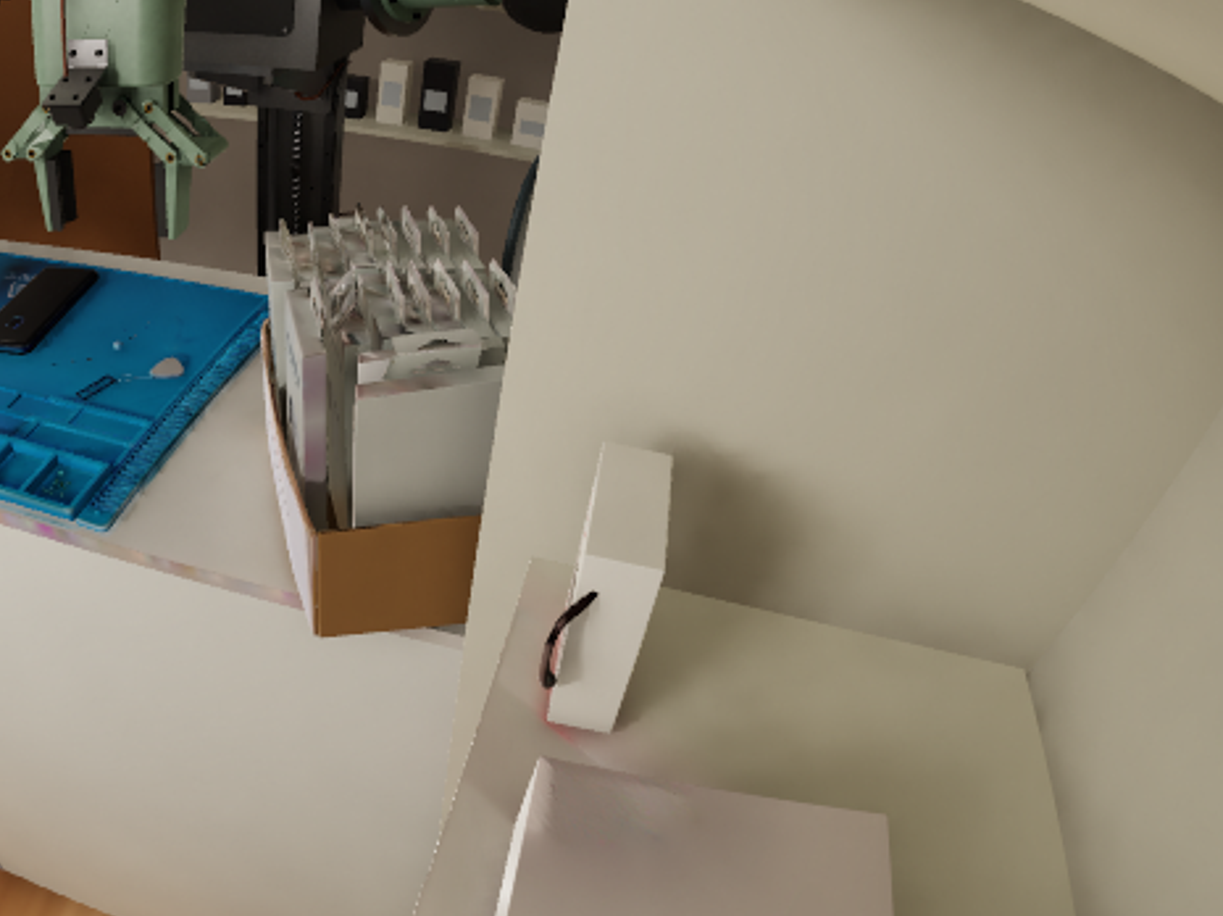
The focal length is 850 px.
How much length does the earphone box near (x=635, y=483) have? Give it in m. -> 0.126 m
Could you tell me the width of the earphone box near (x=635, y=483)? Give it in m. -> 0.032 m
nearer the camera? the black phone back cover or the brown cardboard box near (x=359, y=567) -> The brown cardboard box
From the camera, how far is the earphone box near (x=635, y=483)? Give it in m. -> 0.337 m
